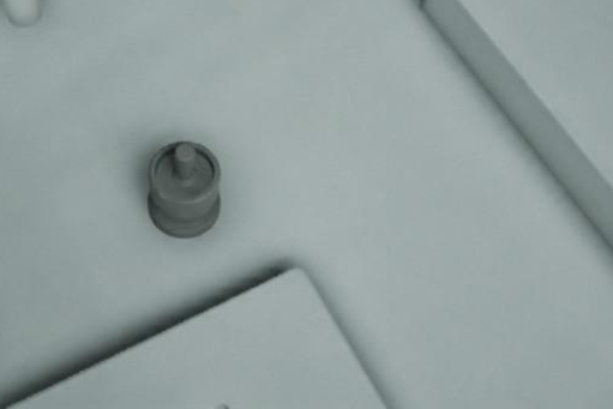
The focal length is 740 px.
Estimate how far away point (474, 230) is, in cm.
15.6
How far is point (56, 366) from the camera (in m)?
0.13
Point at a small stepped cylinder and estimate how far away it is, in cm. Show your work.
Position in the image: (186, 185)
Edge pixels: (150, 190), (219, 190)
Size in the image = 219 - 150 = 69 px
Physical size ≈ 1.3 cm
Depth = focal length * physical size / size in the image = 740 * 1.3 / 69 = 13.9 cm
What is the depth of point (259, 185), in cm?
15.6
